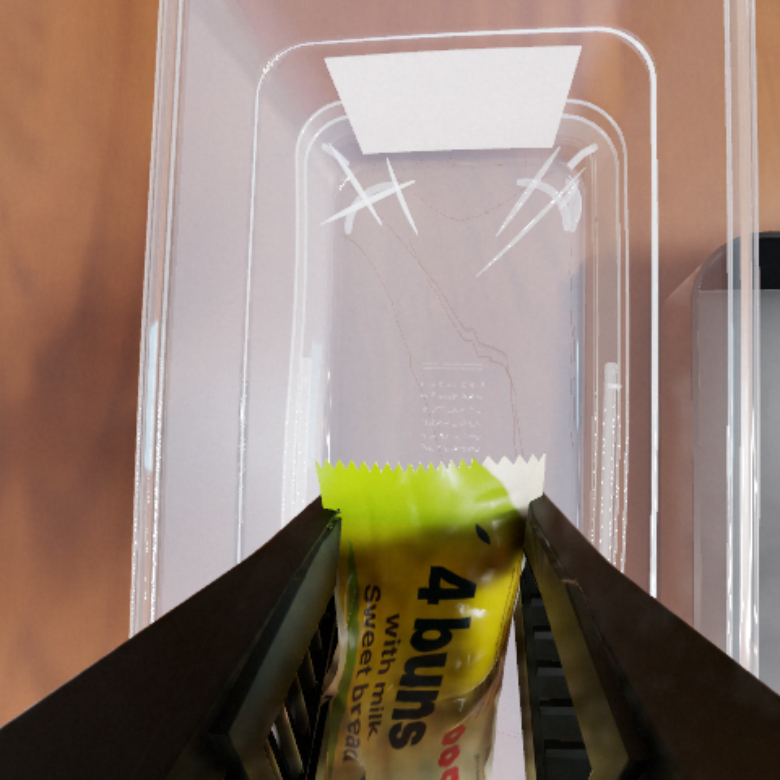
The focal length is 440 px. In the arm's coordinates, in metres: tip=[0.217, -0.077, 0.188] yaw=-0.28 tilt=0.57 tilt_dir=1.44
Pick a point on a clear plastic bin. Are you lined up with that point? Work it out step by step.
Clear plastic bin: pixel (535, 291)
Going straight down, the gripper lands at: (452, 459)
Offset right in the image ≈ 0.034 m
Offset up in the image ≈ 0.073 m
Image right, in the arm's axes = (cos(yaw), sin(yaw)) = (cos(-0.28), sin(-0.28)) = (0.961, -0.276)
Image up, in the arm's axes = (-sin(yaw), cos(yaw)) = (0.276, 0.961)
Move = offset right * image right + offset up * image up = 0.034 * (0.961, -0.276) + 0.073 * (0.276, 0.961) = (0.053, 0.061) m
New position = tip + move = (0.217, -0.077) + (0.053, 0.061) = (0.270, -0.016) m
Distance to move = sqrt(0.053^2 + 0.061^2) = 0.081 m
Lined up (within 0.02 m)? 0.081 >= 0.02, so no
